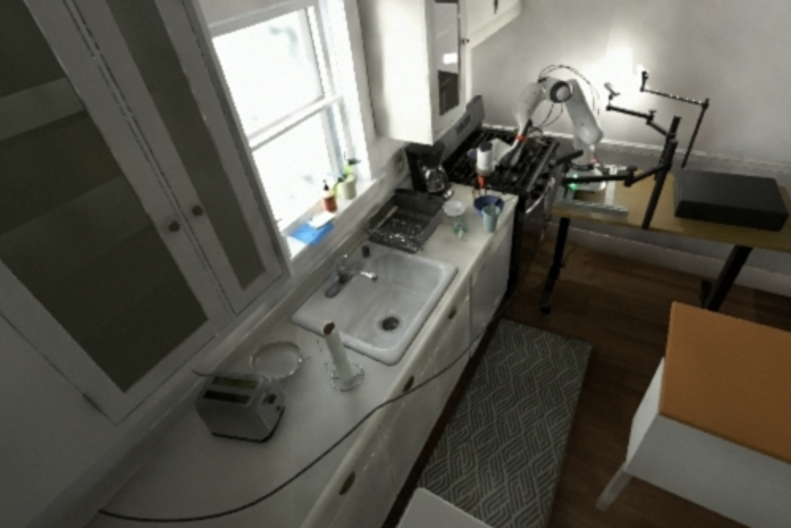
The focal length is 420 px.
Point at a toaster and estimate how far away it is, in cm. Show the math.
Position in the image: (254, 395)
Edge pixels: (195, 399), (283, 413)
Span in the image = sqrt((283 - 195)^2 + (413 - 399)^2) = 89 px
Actual span ≈ 29.8 cm
Depth = focal length * actual span / span in the image = 420 * 29.8 / 89 = 140.6 cm
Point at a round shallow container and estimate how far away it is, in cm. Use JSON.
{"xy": [286, 359], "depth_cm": 168.5}
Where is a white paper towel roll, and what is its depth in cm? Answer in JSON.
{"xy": [341, 360], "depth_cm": 149.2}
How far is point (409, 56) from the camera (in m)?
1.808
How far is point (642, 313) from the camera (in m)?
2.828
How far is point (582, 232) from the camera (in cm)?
332.5
